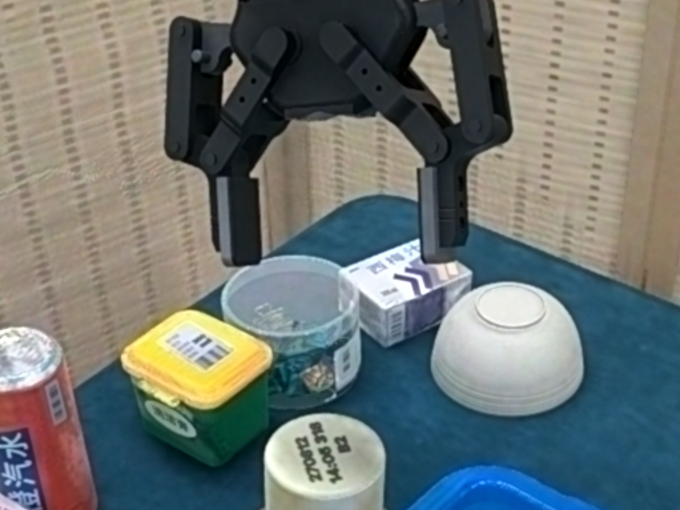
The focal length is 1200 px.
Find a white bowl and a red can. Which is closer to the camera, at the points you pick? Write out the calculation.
White bowl: pixel (499, 342), depth ≈ 86.7 cm
Red can: pixel (23, 418), depth ≈ 69.7 cm
Compare the depths: 69.7 < 86.7
Answer: red can
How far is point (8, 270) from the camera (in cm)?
138.5
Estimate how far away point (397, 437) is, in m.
0.862
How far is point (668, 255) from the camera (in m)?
1.426
